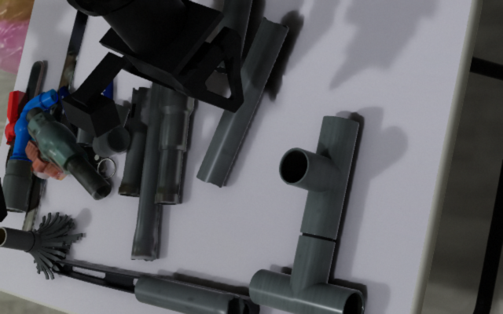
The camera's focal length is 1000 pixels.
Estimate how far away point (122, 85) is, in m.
1.09
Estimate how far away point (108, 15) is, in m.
0.78
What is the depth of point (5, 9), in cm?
162.2
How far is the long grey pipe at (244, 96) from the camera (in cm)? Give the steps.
Physical size ≈ 16.2 cm
Opposite edges: (208, 182), (276, 22)
Size in the image = √((276 − 208)² + (182 − 22)²) = 174 px
Distance = focal length × physical size ÷ size in the image = 1000 × 16.2 ÷ 174 = 93.1 cm
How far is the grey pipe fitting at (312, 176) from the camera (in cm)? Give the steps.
Physical size ≈ 10.1 cm
Opposite edges: (301, 232), (324, 116)
Size in the image = √((324 − 301)² + (232 − 116)²) = 118 px
Distance = focal length × physical size ÷ size in the image = 1000 × 10.1 ÷ 118 = 85.6 cm
